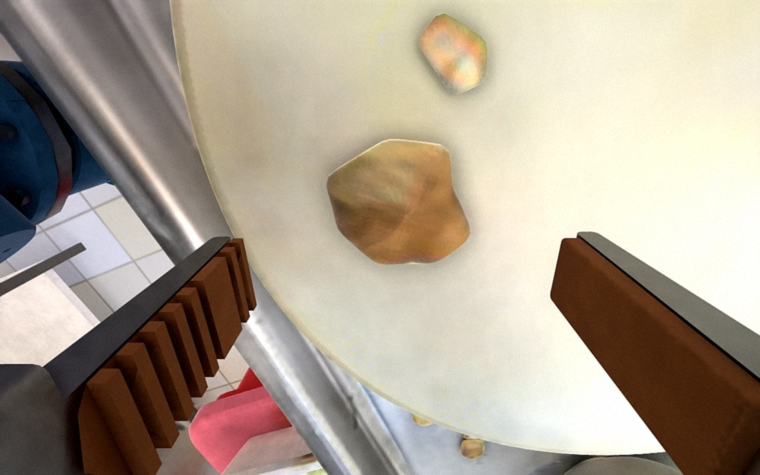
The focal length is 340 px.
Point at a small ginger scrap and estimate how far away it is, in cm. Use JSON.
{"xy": [462, 63], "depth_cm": 10.3}
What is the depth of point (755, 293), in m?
0.14
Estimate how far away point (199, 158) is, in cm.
19.7
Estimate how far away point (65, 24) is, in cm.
15.6
